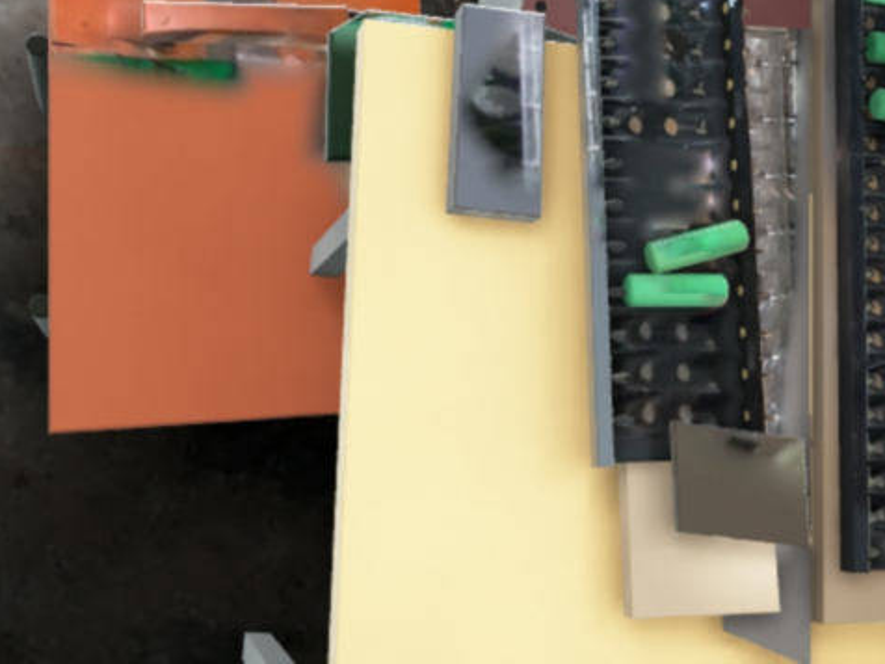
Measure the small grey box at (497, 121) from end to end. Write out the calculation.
True size: about 13.2 cm
Opposite edges: (493, 219), (503, 9)
Apparent size = sqrt((503 - 493)^2 + (219 - 9)^2) = 210 px
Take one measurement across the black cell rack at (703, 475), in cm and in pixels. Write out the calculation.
True size: about 10.8 cm
Opposite edges: (586, 293), (758, 282)
Apparent size = sqrt((758 - 586)^2 + (293 - 282)^2) = 172 px
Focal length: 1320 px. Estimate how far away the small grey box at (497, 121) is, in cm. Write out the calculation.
Depth = focal length * true size / apparent size = 1320 * 13.2 / 210 = 83.0 cm
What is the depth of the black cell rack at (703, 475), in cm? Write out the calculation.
Depth = focal length * true size / apparent size = 1320 * 10.8 / 172 = 82.9 cm
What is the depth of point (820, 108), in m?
0.861
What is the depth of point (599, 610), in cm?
79.6
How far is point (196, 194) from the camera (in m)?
1.240
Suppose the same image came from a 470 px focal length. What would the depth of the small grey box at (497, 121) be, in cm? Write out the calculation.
Depth = focal length * true size / apparent size = 470 * 13.2 / 210 = 29.5 cm
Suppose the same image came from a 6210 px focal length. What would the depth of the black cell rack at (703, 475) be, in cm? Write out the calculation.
Depth = focal length * true size / apparent size = 6210 * 10.8 / 172 = 389.9 cm
